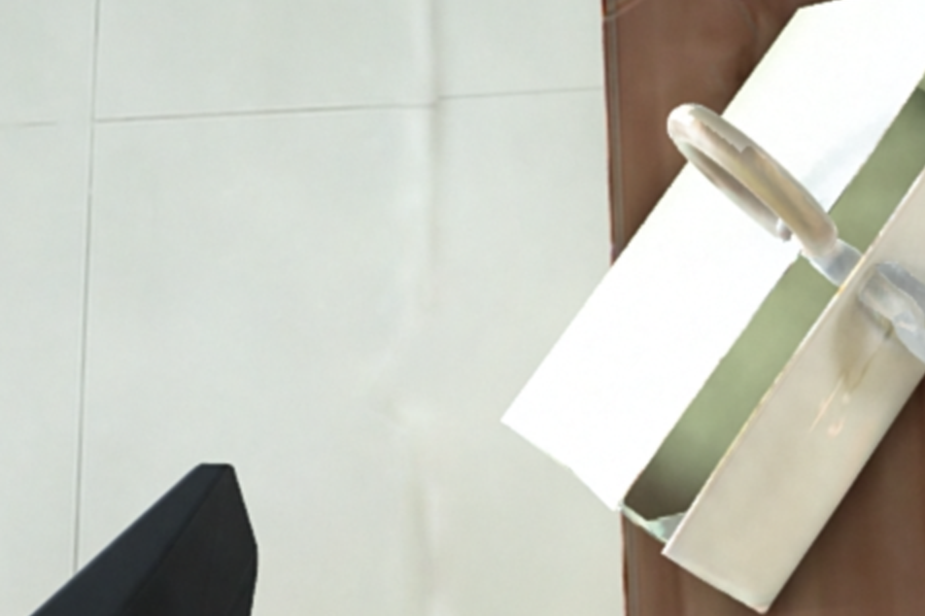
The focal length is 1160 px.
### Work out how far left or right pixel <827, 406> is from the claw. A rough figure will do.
4 centimetres right

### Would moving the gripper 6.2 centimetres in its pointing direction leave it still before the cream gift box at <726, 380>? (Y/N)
Y

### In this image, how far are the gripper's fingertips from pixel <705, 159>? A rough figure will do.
12 centimetres

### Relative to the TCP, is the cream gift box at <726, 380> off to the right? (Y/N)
Y

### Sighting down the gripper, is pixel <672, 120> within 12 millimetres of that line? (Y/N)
N

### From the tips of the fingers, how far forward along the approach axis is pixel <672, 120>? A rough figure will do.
11 centimetres

